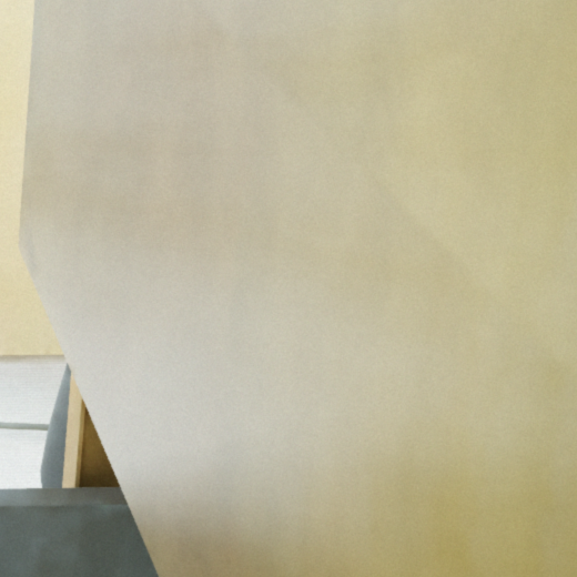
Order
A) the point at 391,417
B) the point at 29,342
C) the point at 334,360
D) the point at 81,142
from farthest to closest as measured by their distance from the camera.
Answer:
the point at 29,342 > the point at 81,142 > the point at 334,360 > the point at 391,417

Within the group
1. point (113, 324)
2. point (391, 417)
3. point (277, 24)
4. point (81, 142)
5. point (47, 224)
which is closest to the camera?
point (391, 417)

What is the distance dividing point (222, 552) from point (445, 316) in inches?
4.36

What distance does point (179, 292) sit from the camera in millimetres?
374

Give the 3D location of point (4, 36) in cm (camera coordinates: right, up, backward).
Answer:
(-23.9, 21.3, -178.7)

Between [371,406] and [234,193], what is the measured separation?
3.05 inches

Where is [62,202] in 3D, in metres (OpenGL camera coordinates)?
(-0.052, 0.020, -0.493)

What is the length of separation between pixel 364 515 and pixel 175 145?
0.125m

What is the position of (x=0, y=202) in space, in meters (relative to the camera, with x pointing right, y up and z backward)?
(-0.249, 0.074, -1.834)

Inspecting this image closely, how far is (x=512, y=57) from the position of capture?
22.3cm

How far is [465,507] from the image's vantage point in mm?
235

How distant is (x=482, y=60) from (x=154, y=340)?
17.2cm

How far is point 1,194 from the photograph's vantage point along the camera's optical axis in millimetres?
1832

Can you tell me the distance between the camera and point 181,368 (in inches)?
14.64

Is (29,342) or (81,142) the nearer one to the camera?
(81,142)

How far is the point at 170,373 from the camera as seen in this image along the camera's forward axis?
0.380 m

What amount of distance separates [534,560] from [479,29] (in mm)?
59

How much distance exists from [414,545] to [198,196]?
0.404ft

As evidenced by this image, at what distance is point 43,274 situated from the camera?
1.698 ft

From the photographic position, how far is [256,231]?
323 millimetres

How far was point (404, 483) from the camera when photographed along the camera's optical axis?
0.255m

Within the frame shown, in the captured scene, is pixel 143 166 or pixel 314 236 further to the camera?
pixel 143 166

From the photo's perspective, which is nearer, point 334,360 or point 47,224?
point 334,360
